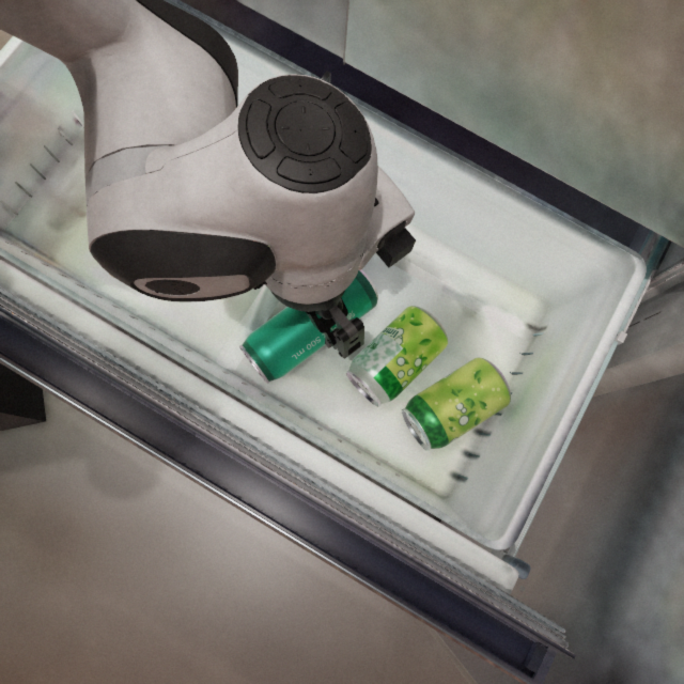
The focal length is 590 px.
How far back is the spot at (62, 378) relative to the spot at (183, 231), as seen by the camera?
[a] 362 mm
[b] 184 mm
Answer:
[b] 184 mm
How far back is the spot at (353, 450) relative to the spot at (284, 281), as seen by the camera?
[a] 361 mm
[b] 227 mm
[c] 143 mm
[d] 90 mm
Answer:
[b] 227 mm
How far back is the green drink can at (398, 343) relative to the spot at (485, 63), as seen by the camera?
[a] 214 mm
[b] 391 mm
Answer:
[a] 214 mm
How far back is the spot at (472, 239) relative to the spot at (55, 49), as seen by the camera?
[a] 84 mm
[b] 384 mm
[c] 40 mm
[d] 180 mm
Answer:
[b] 384 mm
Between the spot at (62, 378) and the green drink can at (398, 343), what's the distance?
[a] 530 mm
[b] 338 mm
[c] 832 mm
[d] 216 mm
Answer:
[b] 338 mm
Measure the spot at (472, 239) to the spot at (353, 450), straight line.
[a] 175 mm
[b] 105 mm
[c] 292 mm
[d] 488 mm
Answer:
[c] 292 mm
